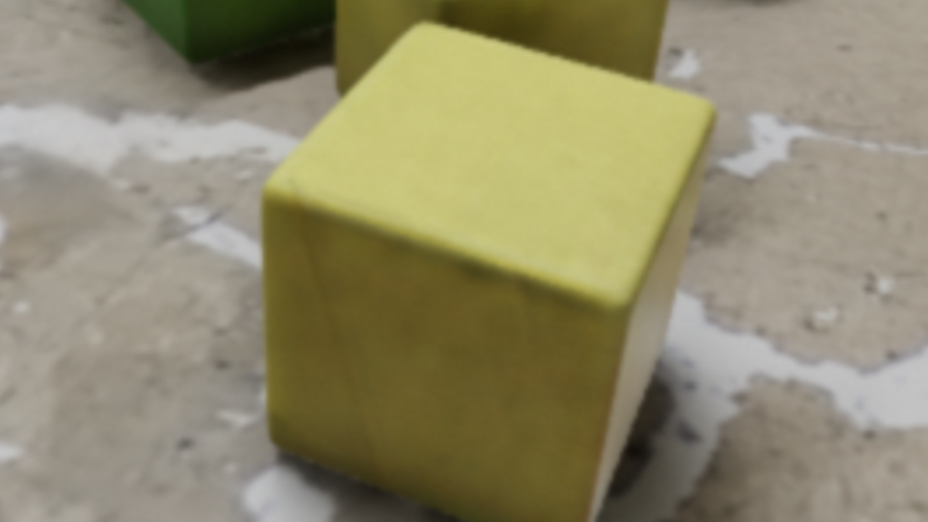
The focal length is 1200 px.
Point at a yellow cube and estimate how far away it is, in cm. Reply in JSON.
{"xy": [495, 250], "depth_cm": 8.7}
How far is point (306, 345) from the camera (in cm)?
9.8
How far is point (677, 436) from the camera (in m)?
0.11
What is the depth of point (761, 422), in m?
0.12
